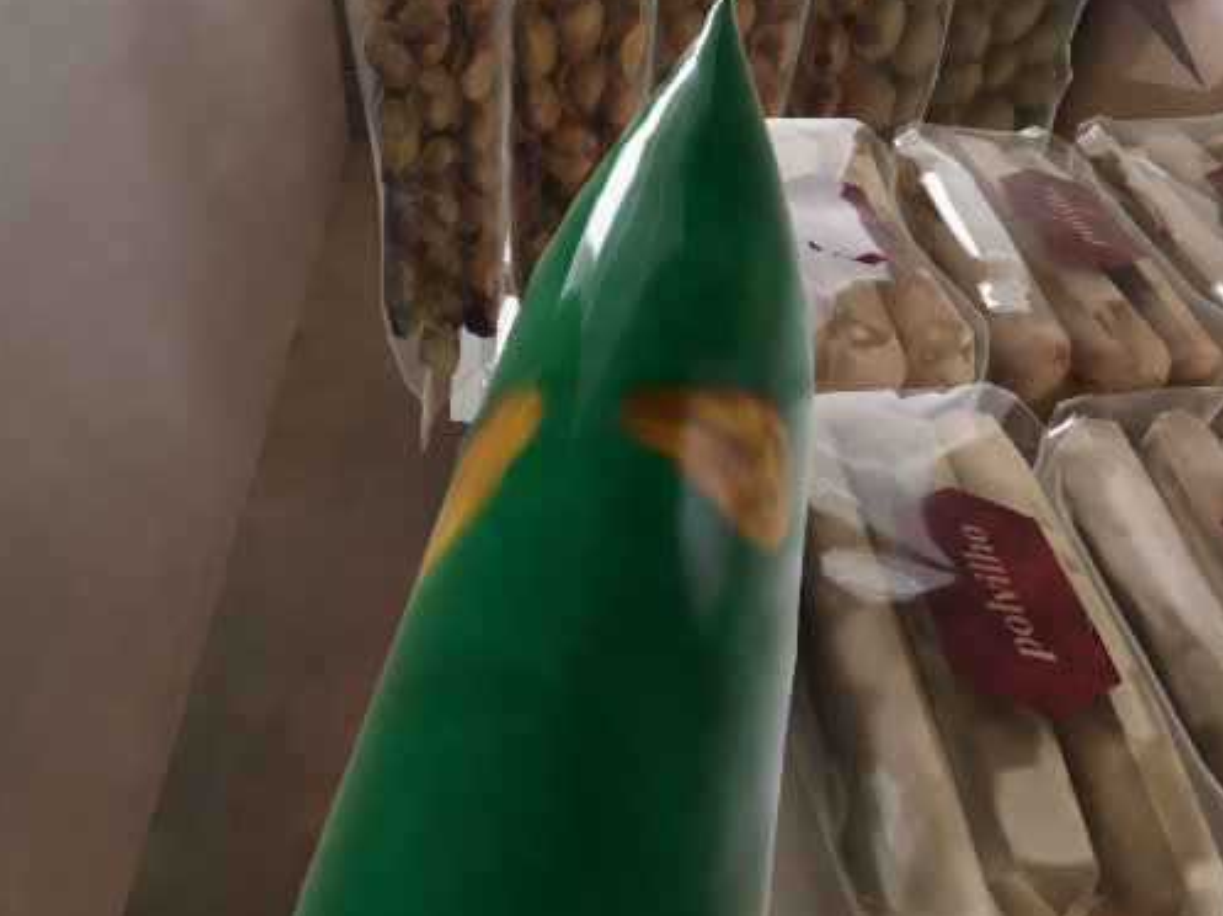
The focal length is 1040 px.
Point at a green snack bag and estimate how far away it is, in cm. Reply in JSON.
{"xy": [463, 909], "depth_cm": 9.8}
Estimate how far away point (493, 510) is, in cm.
13.2
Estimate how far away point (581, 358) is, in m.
0.144
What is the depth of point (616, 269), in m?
0.155
